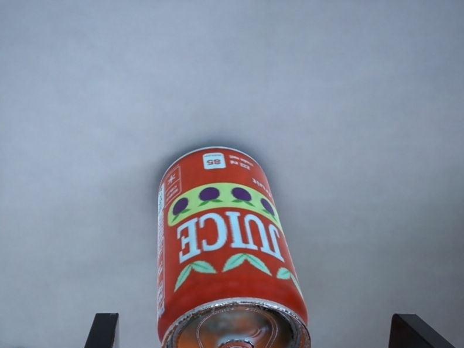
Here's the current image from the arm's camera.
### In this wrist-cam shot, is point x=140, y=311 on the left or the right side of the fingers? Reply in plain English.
Looks like left.

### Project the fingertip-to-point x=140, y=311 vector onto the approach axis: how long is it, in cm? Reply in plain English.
13.9 centimetres along the approach axis.

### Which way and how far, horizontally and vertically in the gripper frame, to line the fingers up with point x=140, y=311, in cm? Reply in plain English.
It's 4.3 centimetres left and 5.8 centimetres down.

